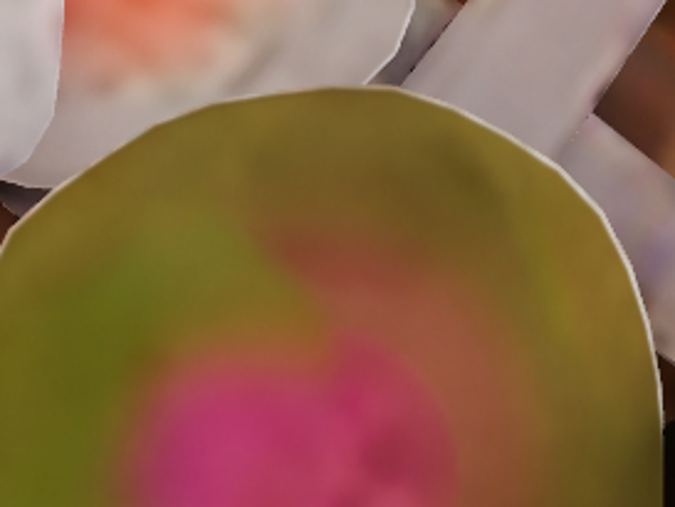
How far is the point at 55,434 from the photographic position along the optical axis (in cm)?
10.3

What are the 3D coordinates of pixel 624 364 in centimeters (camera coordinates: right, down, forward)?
(2.3, 0.9, 10.8)

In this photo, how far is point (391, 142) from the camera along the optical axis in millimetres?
106

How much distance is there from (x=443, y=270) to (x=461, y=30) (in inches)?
2.35

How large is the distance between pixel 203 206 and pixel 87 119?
4.9cm

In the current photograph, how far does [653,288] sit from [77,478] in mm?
83

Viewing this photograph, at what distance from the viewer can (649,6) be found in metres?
0.16

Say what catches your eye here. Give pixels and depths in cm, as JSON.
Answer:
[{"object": "green cracker", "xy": [231, 485], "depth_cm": 10.4}]

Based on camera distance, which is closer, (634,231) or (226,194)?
(226,194)

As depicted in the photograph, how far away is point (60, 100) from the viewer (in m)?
0.15

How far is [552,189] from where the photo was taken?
108 millimetres

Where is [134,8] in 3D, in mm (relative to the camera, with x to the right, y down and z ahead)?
(-23, -28, 149)

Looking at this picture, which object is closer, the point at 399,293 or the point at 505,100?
the point at 399,293

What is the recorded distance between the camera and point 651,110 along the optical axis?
17.3 cm

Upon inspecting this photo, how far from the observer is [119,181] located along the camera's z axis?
105mm

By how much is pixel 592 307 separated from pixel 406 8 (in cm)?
5.9

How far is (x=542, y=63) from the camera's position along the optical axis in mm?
160
